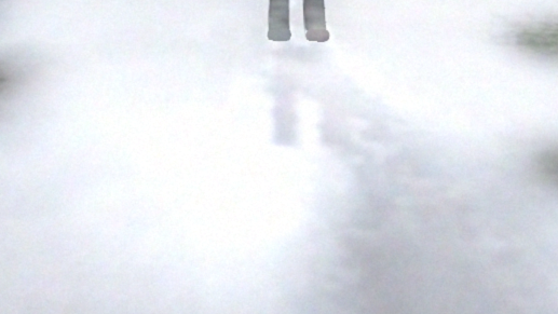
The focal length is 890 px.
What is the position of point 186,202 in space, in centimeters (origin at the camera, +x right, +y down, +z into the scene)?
(-1.4, 0.7, 13.6)

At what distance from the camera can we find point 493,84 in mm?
166

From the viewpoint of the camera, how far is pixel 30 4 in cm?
18.5

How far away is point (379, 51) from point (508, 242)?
5.6cm

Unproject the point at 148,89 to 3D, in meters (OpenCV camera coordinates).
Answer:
(-0.024, -0.012, 0.161)

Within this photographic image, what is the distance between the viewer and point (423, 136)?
152 millimetres

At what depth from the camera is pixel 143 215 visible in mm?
133

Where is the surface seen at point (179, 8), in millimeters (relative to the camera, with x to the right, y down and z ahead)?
(-21, -31, 186)

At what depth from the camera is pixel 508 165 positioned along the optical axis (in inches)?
5.76

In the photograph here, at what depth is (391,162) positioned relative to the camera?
146mm

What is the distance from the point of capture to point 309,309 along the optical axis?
11.9 centimetres

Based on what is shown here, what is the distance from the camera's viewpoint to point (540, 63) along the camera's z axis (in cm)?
17.2

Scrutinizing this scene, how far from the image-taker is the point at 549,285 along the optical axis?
0.125 metres
